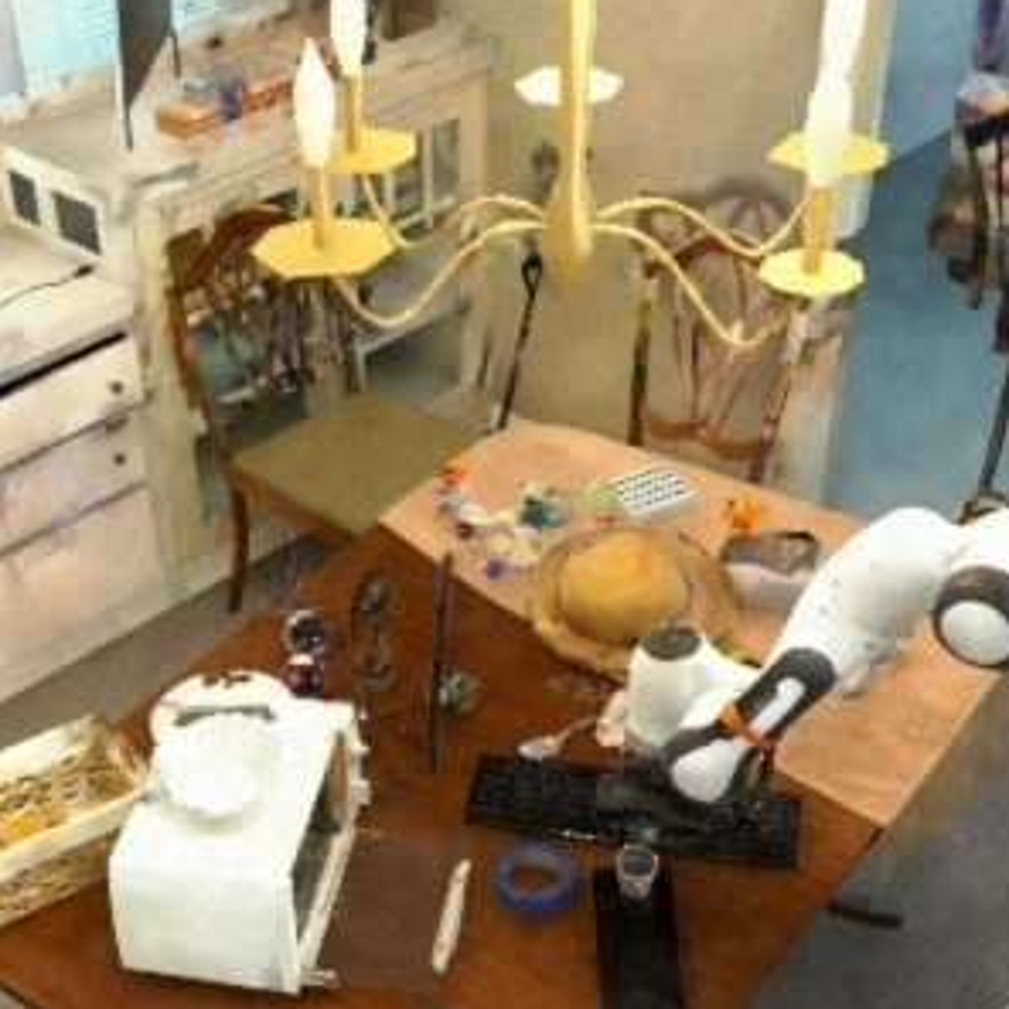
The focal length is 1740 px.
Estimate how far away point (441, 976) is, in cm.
217.2
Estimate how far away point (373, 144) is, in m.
1.80
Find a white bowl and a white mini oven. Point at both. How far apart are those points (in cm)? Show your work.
White bowl: pixel (209, 768), depth ~ 220.9 cm
White mini oven: pixel (315, 901), depth ~ 224.0 cm
Offset in the image plane ~ 22.0 cm
Depth offset = 224.0 - 220.9 = 3.1 cm
Total distance = sqrt(offset in the image plane**2 + depth offset**2) = sqrt(22.0**2 + 3.1**2) = 22.2 cm
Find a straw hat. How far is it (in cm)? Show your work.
Position in the image: (611, 605)
Edges: (531, 623), (718, 566)
Apparent span = sqrt((718 - 531)**2 + (623 - 566)**2) = 195 px
Real span ~ 30.7 cm
Depth = focal length * real span / apparent span = 1740 * 30.7 / 195 = 273.9 cm
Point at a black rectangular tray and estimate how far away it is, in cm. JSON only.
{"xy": [642, 997], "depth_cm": 210.5}
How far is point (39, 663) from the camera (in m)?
3.95
